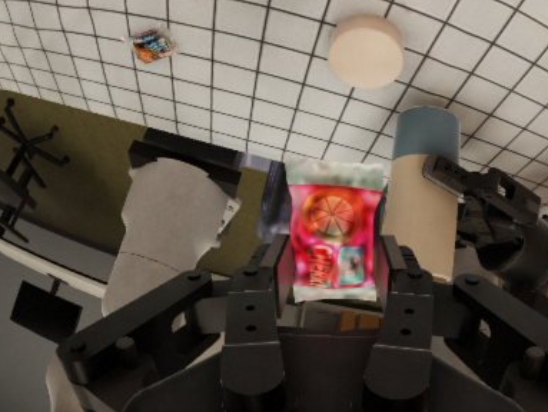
Query: Less than 100 cm from the camera: is that where pixel column 266, row 228 is? Write 1 for yes and 0 for no.
Result: 1
Query: I need the depth offset of pixel column 40, row 46 relative to the red wrapped candy at column 331, row 215, please.
Result: 21.0 cm
Query: Give me the depth of the dark brown wrapped candy at column 155, row 39.
Result: 31.4 cm
Query: Using depth, how far is the red wrapped candy at column 331, row 215 from the dark brown wrapped candy at column 155, row 39?
Result: 27.4 cm
Query: Compute the depth of pixel column 105, row 302 in camera coordinates.
Result: 41.8 cm
Query: Depth of pixel column 265, row 115 from the viewer?
Result: 38.9 cm
Query: Find the distance between pixel column 541, row 195 and the camera.
Result: 39.2 cm
